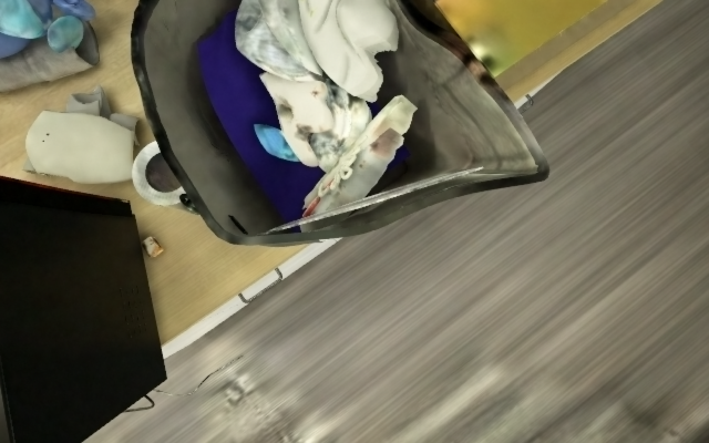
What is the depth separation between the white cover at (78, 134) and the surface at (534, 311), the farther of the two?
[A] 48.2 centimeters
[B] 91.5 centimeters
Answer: [B]
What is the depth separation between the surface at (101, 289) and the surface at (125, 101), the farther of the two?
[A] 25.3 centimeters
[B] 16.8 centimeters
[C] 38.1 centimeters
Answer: [B]
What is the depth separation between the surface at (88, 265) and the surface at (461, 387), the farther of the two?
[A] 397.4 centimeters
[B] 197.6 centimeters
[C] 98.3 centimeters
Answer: [C]
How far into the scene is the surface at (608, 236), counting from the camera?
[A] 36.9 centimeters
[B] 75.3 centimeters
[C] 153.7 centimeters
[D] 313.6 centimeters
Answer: [C]
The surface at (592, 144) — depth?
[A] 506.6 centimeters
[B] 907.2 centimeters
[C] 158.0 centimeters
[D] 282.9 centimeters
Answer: [C]
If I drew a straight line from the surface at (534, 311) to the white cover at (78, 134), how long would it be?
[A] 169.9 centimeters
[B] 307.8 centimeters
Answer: [A]
